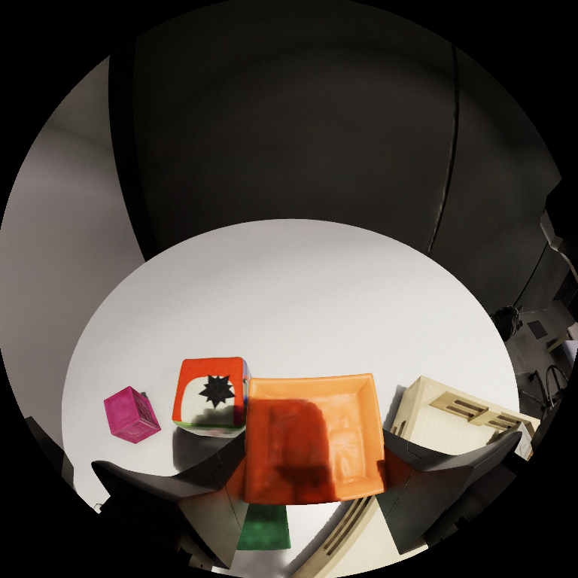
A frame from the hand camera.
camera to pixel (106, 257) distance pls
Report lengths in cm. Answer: approximately 59.2cm
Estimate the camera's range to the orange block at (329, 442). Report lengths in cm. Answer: approximately 6.1cm
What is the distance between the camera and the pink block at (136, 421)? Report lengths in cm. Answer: approximately 15.2cm
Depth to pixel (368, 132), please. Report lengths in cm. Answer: approximately 57.2cm
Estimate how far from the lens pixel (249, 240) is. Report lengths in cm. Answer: approximately 59.8cm
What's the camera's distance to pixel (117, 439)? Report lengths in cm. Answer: approximately 15.9cm
